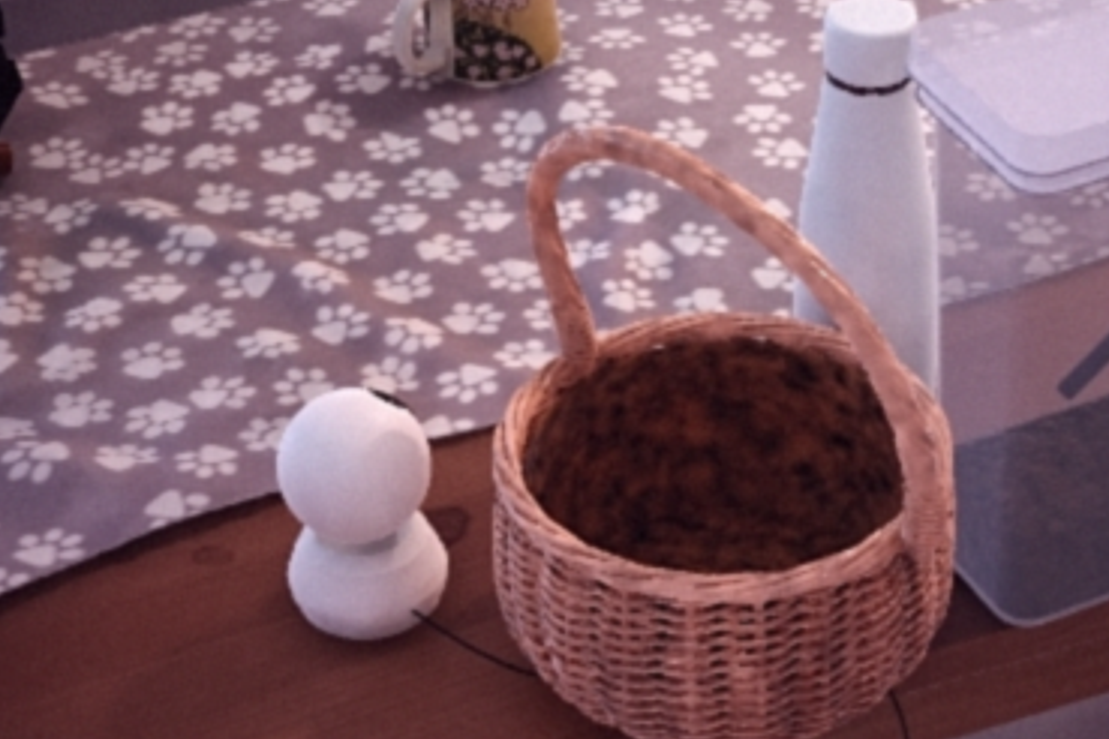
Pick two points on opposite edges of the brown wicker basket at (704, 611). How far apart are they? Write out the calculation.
Physical size ≈ 20.1 cm
Opposite edges: (492, 440), (952, 440)
Apparent size = 952 - 492 = 460 px
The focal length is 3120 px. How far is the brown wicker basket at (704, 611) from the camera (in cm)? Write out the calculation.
Distance from the camera = focal length * physical size / apparent size = 3120 * 20.1 / 460 = 136.3 cm
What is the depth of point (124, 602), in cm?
144.8
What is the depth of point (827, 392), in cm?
145.2
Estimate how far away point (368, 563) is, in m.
1.41
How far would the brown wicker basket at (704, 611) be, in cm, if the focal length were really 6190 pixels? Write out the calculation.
Distance from the camera = focal length * physical size / apparent size = 6190 * 20.1 / 460 = 270.5 cm
